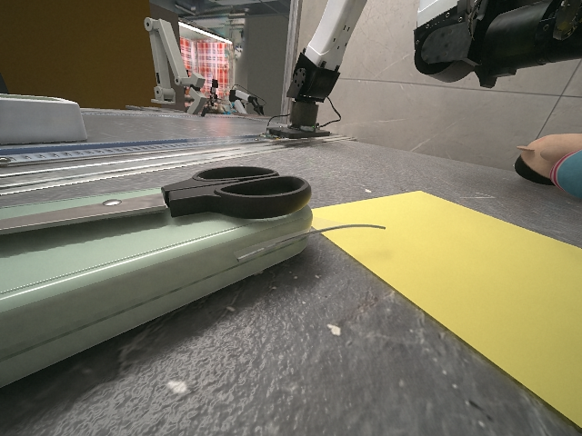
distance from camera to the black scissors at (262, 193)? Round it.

13 centimetres

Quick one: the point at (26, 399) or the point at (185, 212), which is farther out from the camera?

the point at (185, 212)

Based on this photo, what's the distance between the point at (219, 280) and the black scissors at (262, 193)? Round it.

6 centimetres

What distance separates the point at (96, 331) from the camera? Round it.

7 centimetres

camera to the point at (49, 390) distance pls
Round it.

7 centimetres

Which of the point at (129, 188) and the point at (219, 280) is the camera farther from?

the point at (129, 188)

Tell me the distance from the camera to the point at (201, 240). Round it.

9 centimetres

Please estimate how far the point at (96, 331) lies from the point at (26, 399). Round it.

2 centimetres

